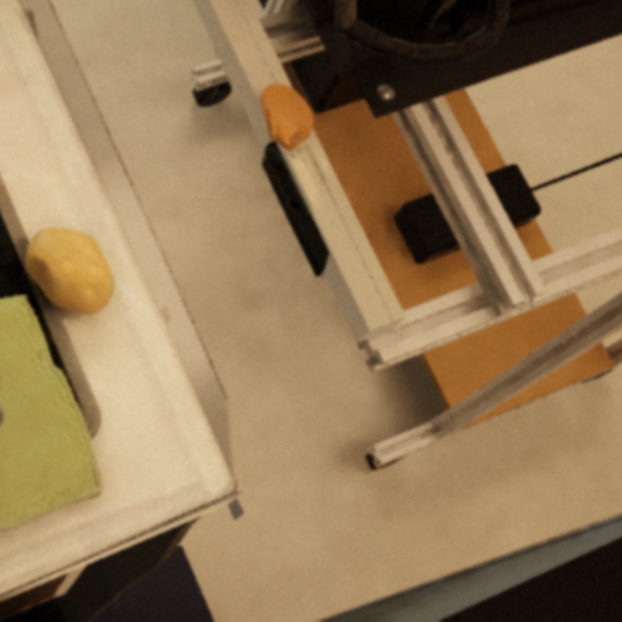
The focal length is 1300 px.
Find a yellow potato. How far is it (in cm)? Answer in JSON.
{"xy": [64, 254], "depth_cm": 60.5}
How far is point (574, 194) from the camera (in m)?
1.48
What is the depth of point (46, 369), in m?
0.61
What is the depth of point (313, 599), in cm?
128.7
